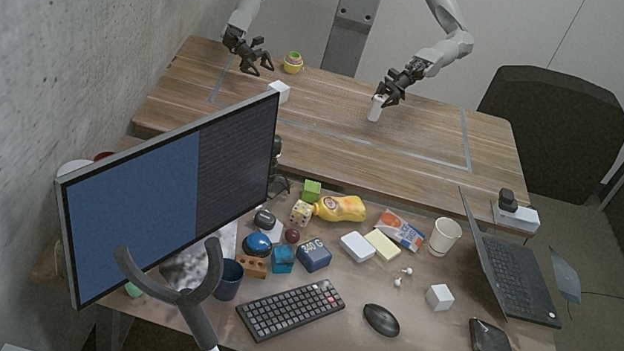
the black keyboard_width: 0.1m
